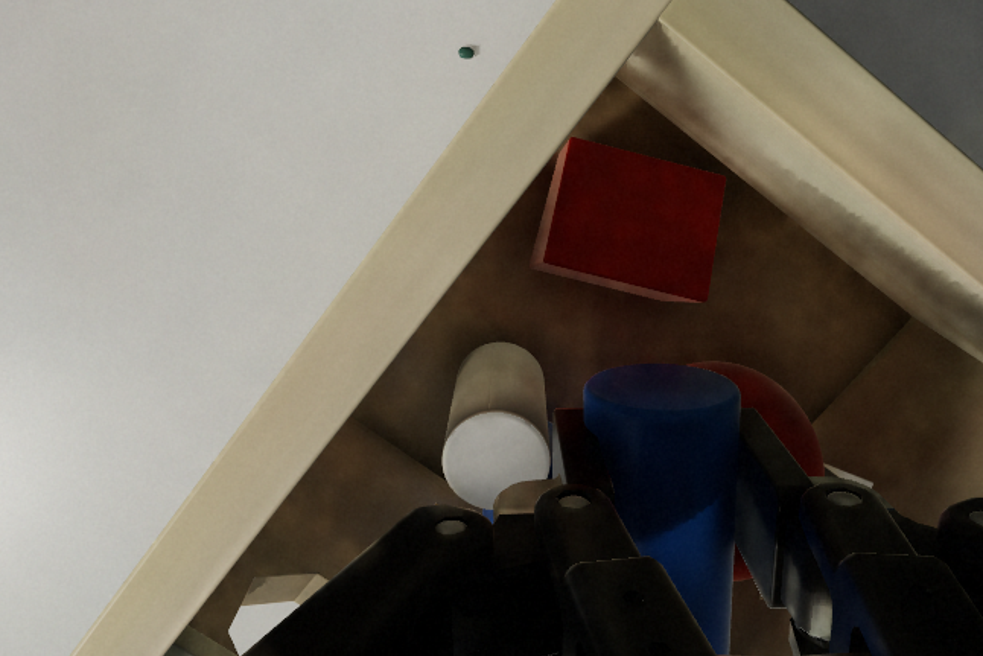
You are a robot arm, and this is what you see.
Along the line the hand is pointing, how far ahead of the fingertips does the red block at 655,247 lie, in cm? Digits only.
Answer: 3.2
